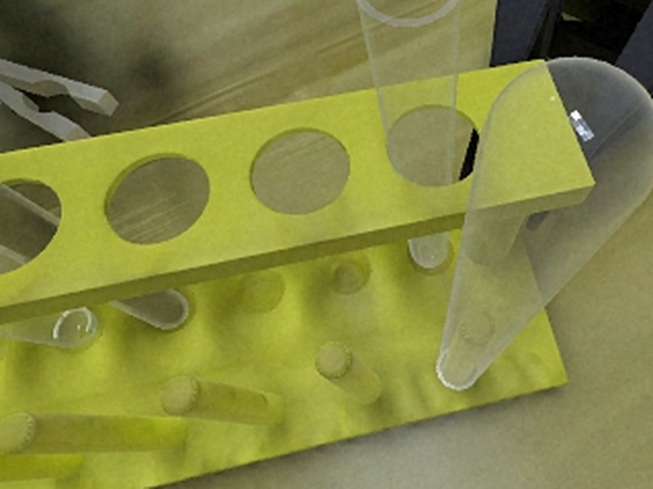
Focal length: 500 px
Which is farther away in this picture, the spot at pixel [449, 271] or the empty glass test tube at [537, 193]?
spot at pixel [449, 271]
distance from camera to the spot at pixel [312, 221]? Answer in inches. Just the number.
4.4
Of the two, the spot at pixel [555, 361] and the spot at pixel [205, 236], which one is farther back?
spot at pixel [555, 361]
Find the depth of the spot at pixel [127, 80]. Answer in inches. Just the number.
10.0
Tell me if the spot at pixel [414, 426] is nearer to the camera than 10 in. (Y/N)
Y
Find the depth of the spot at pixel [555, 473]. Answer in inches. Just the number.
6.4
